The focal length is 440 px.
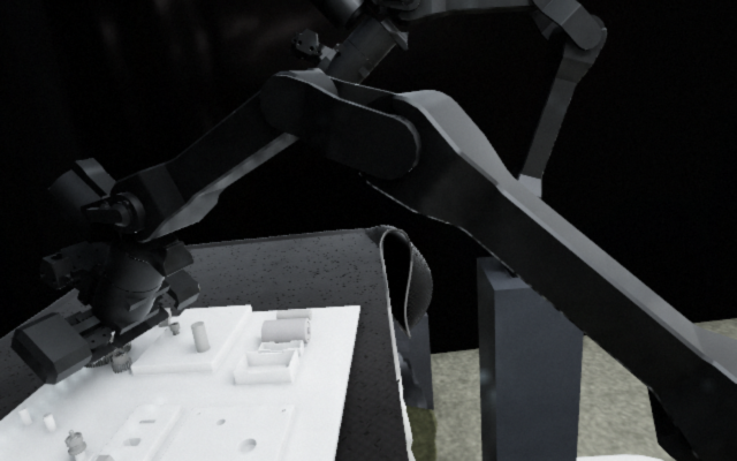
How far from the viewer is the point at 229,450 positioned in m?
0.399

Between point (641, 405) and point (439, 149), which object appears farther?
point (641, 405)

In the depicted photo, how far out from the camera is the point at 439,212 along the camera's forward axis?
0.850ft

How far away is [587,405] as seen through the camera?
1529 millimetres

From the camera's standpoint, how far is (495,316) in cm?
69.9

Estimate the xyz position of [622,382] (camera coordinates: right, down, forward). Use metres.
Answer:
(0.941, 0.561, 1.623)

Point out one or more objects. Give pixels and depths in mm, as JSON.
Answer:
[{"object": "large grey cylinder", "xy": [294, 331], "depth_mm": 560}]

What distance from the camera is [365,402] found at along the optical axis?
1.520 ft

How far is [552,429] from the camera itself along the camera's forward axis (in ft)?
2.498

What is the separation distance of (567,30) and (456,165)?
48.3 centimetres

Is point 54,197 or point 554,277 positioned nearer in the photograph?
point 554,277

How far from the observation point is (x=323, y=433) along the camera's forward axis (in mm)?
418

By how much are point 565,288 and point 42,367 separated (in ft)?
1.474

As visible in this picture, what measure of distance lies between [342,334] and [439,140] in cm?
40.4

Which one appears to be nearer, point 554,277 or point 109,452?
point 554,277

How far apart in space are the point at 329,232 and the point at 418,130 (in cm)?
82.0

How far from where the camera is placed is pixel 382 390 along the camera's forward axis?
1.575 ft

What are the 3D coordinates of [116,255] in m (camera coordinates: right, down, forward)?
(-0.234, 0.023, 0.408)
